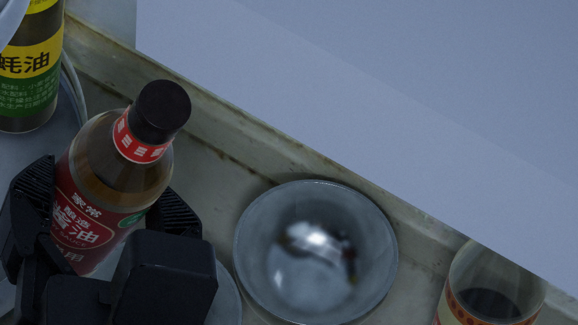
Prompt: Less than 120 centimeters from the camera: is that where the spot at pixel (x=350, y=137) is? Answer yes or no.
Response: Yes.

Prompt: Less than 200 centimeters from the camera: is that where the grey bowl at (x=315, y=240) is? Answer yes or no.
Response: Yes.

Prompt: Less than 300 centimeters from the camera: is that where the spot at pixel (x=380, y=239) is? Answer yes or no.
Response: Yes.

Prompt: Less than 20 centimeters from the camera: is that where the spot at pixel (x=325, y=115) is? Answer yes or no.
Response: No.

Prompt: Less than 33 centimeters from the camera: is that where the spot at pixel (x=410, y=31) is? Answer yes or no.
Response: No.

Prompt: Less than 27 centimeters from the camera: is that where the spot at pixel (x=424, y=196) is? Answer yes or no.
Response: No.

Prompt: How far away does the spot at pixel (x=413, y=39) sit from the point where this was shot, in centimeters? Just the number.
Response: 56.1

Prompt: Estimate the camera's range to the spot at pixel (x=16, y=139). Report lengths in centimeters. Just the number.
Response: 146.5

